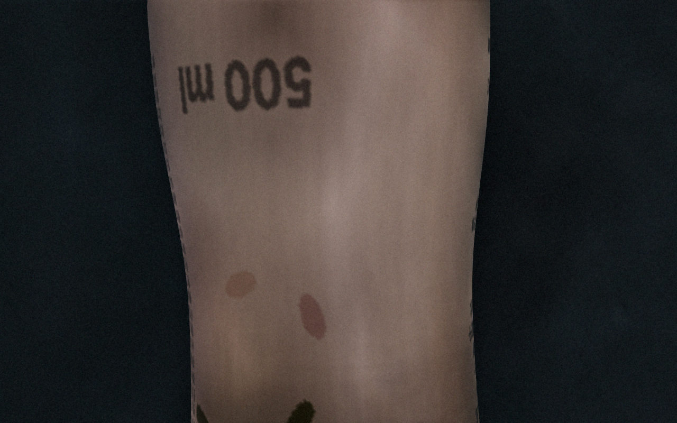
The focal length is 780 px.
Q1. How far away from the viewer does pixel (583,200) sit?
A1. Roughly 18.8 centimetres

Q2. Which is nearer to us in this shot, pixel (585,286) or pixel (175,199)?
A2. Pixel (175,199)

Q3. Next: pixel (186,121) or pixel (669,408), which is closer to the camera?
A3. Pixel (186,121)

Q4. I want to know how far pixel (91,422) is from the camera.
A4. Roughly 19.4 centimetres

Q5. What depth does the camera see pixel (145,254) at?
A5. Roughly 19.0 centimetres

